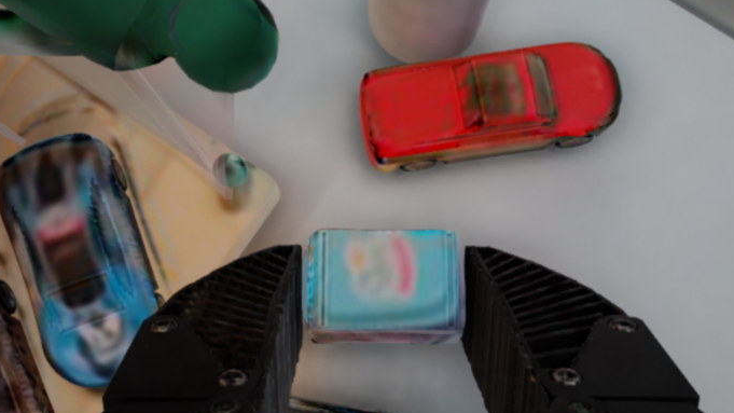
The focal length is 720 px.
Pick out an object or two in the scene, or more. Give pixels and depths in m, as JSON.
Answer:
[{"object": "red toy car", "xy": [507, 114], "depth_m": 0.192}, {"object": "blue racer", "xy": [85, 234], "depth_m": 0.172}]

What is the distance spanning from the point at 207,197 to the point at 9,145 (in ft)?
0.188

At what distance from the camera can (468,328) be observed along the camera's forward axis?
0.580 ft

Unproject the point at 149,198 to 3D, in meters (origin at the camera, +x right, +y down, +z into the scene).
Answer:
(-0.059, -0.002, 0.194)

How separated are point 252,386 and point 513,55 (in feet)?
0.399

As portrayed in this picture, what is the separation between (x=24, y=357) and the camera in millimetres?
177

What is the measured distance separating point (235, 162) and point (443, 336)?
69mm

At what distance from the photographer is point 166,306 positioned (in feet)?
0.477

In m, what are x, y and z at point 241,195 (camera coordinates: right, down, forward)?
(-0.034, -0.003, 0.194)

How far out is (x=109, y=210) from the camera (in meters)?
0.178

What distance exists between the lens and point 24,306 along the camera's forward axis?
187 mm

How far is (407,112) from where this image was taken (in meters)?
0.196

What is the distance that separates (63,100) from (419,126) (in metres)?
0.100

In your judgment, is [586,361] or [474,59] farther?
[474,59]

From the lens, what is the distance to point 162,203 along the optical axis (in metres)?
0.193

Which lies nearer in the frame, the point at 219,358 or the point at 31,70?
the point at 219,358

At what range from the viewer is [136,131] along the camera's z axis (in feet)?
0.648
